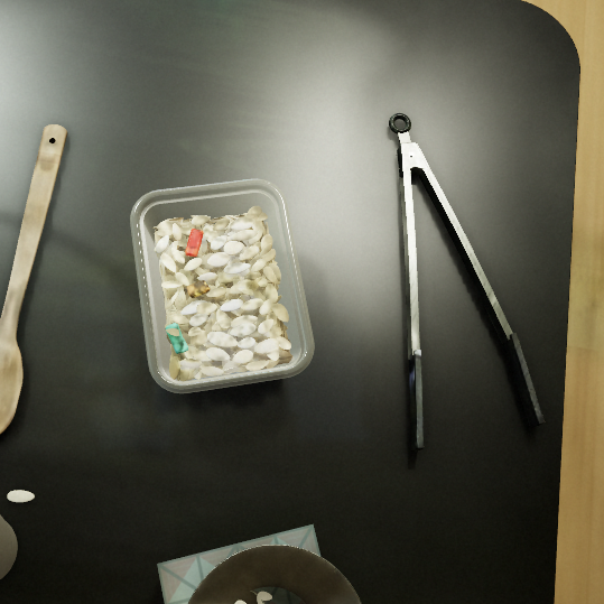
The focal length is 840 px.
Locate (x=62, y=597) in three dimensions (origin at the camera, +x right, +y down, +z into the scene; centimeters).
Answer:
(-19.7, 24.2, 69.3)

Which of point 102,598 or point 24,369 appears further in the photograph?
point 24,369

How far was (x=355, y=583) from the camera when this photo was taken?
0.721 m

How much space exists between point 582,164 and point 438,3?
0.868m

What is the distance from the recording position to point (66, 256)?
0.777m

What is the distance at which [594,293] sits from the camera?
5.213ft

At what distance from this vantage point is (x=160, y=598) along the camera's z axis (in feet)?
2.298

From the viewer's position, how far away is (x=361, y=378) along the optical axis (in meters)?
0.773

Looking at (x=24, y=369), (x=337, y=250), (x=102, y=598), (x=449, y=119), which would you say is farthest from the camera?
(x=449, y=119)

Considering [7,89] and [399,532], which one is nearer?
[399,532]

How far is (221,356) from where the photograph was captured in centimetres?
72.1

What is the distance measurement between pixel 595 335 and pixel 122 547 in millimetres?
1110

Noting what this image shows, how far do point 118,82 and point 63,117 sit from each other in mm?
65

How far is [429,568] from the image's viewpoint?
73.0 cm

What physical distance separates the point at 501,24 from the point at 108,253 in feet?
1.583

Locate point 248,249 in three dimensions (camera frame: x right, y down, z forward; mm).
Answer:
(-48, -47, 751)

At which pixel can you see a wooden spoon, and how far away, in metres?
(5, 377), 0.732 metres

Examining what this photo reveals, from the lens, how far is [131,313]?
0.768 meters

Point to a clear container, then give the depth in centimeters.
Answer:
(237,201), 75.9 centimeters
